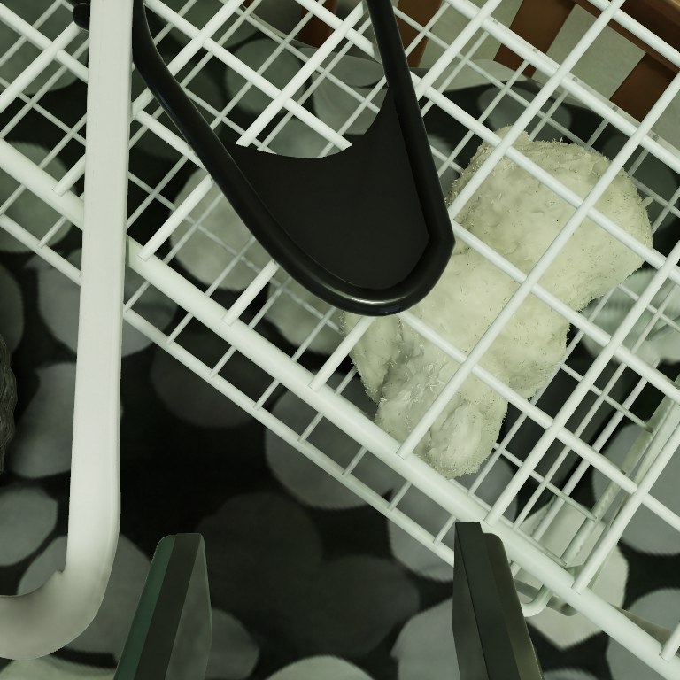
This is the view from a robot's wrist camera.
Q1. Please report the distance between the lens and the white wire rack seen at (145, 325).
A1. Approximately 38.7 centimeters.

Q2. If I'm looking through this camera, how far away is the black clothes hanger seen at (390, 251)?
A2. Approximately 19.4 centimeters.

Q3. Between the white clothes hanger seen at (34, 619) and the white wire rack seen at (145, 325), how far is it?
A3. Approximately 23.0 centimeters.

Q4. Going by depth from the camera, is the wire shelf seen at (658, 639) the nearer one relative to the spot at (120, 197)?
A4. No.

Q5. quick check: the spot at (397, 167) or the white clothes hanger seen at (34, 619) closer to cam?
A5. The white clothes hanger seen at (34, 619).

